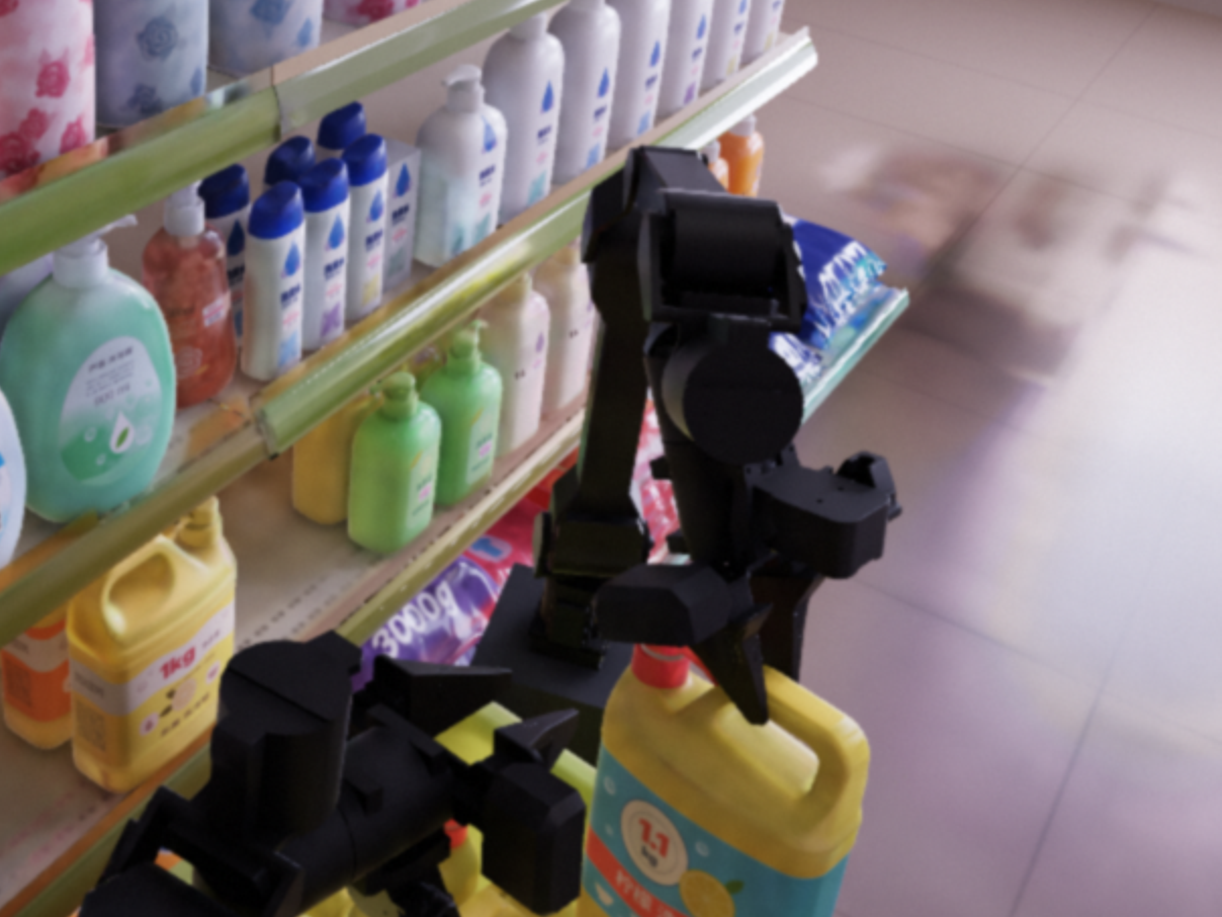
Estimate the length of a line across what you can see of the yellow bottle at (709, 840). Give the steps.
True size ≈ 15.2 cm
Endpoints: (588, 823), (847, 861)
Size in the image = √((847 - 588)² + (861 - 823)²) = 262 px
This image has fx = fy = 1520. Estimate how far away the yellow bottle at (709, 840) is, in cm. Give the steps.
Distance = focal length · true size / size in the image = 1520 · 15.2 / 262 = 88.2 cm
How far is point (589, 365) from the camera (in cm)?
188.0
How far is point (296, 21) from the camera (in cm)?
107.9
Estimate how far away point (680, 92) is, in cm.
178.6
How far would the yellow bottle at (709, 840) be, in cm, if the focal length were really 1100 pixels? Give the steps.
Distance = focal length · true size / size in the image = 1100 · 15.2 / 262 = 63.8 cm
